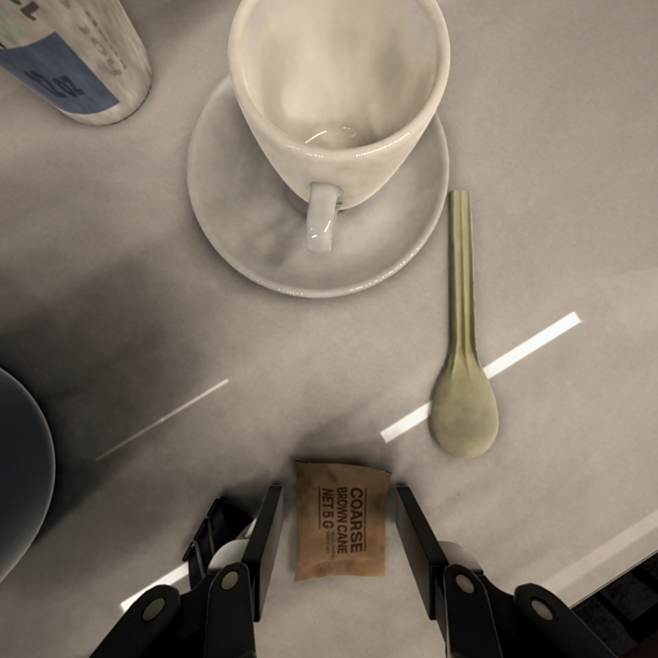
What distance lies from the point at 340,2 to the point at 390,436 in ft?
0.57

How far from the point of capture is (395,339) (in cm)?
11.3

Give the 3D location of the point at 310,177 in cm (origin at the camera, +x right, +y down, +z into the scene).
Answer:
(-0.6, -4.9, 6.4)

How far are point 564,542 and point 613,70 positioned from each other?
26.3 cm

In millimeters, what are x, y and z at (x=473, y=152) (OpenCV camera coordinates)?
(81, -100, 113)

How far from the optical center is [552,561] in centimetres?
11.4

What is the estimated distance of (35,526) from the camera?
98 millimetres

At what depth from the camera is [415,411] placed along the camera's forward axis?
4.44 inches

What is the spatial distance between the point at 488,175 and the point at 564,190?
4.3 centimetres

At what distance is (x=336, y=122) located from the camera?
9.4 cm

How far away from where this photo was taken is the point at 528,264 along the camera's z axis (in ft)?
0.37

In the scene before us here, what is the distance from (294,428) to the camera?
112mm

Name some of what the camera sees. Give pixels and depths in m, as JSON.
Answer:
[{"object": "small white espresso cup", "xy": [384, 59], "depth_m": 0.072}, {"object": "plastic spoon", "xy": [465, 412], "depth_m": 0.103}, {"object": "brown paper packet", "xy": [349, 499], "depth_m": 0.106}]

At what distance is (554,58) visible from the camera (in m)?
0.11

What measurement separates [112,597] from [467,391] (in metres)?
0.21
